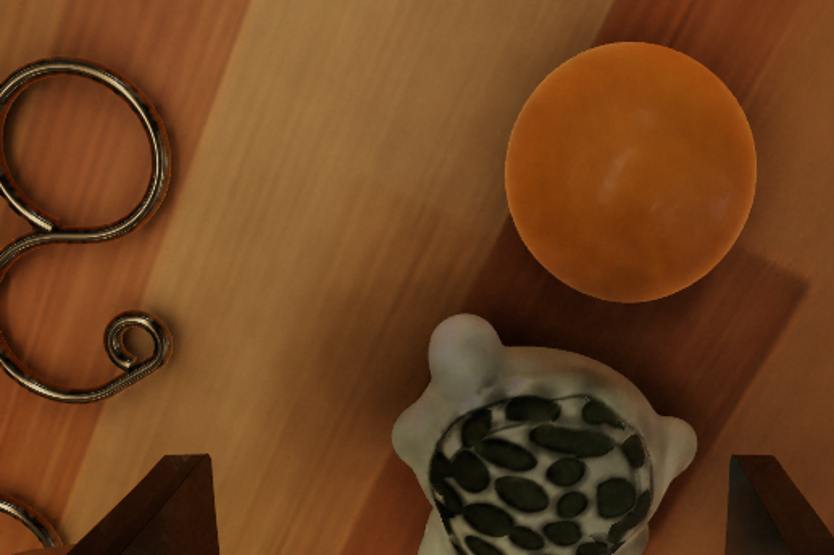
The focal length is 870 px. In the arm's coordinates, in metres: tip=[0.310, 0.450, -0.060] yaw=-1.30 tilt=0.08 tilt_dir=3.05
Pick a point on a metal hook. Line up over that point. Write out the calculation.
Metal hook: at (21, 204)
Where the gripper would land: (483, 413)
Offset right in the picture ≈ -0.089 m
Offset up in the picture ≈ 0.045 m
Picture right, in the arm's axes = (cos(yaw), sin(yaw)) = (cos(-1.30), sin(-1.30)) = (0.267, -0.964)
Picture up, in the arm's axes = (-sin(yaw), cos(yaw)) = (0.964, 0.267)
Move = offset right · picture right + offset up · picture up = -0.089 · (0.267, -0.964) + 0.045 · (0.964, 0.267) = (0.020, 0.098) m
Target = tip + move = (0.310, 0.450) + (0.020, 0.098) = (0.330, 0.548) m
Length of the move = √(0.020² + 0.098²) = 0.100 m
Lined up before moving (within 0.02 m)? 0.100 ≥ 0.02, so no
